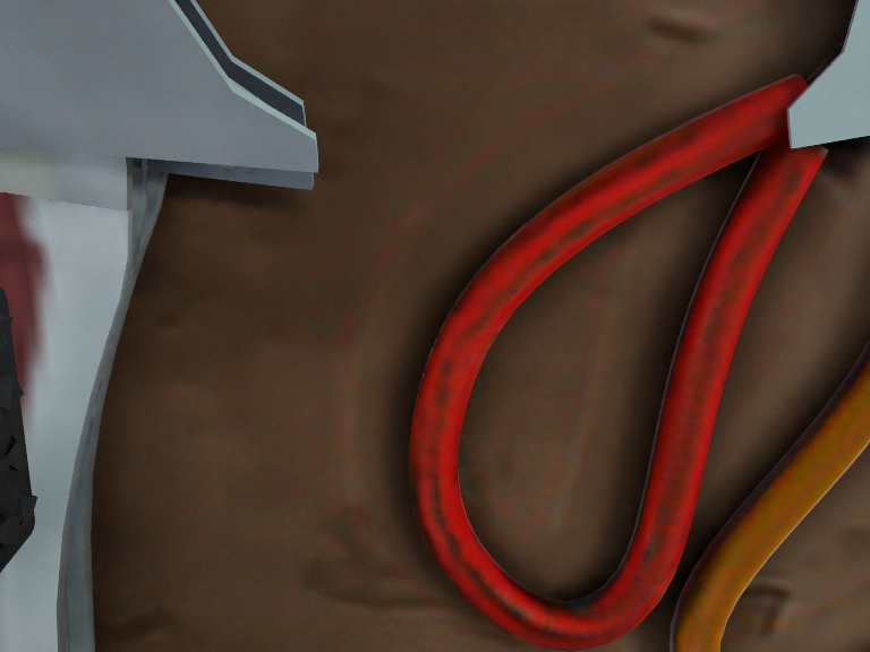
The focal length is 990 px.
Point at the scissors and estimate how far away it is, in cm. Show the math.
Position in the image: (627, 191)
Endpoints: (480, 268), (731, 358)
Span in pixels = √((731 − 480)² + (358 − 268)²) = 267 px
Physical span ≈ 4.4 cm
Distance from the camera = focal length × physical span / span in pixels = 990 × 4.4 / 267 = 16.3 cm
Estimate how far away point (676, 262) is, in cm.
17.0
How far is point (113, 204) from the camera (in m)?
0.132
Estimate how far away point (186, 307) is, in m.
0.176
